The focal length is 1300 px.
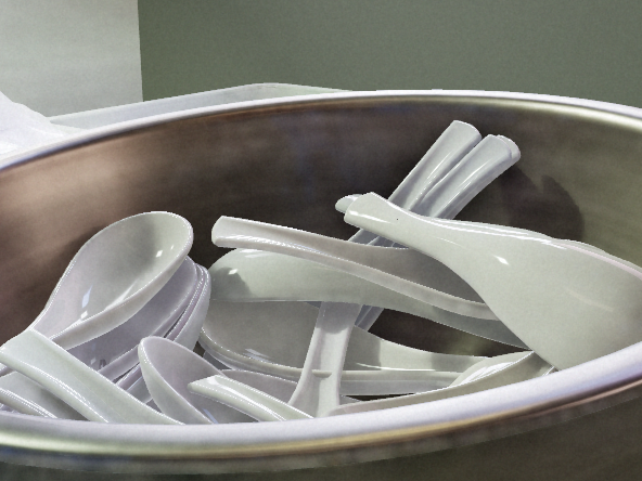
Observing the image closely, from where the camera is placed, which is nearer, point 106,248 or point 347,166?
point 106,248

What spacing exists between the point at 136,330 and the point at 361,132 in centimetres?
10.7

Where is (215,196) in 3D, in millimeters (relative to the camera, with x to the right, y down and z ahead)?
(-37, -15, 454)

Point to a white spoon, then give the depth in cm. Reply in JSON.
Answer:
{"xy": [93, 306], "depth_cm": 40.4}

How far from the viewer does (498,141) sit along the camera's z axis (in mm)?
424

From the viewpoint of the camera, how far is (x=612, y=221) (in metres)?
0.404

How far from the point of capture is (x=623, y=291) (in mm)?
340

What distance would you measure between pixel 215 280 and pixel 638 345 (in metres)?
0.200

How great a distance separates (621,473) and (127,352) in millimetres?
168

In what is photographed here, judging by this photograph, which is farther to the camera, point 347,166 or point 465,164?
point 347,166

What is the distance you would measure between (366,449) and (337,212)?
0.786 ft

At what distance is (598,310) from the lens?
33.8 centimetres

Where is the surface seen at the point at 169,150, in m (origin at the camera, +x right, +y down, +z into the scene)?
(-0.052, -0.031, 0.448)

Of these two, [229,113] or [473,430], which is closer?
[473,430]

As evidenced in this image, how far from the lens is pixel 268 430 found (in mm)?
227

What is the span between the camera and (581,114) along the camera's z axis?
415 mm

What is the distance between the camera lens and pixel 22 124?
1580 millimetres

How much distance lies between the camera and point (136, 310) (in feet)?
1.287
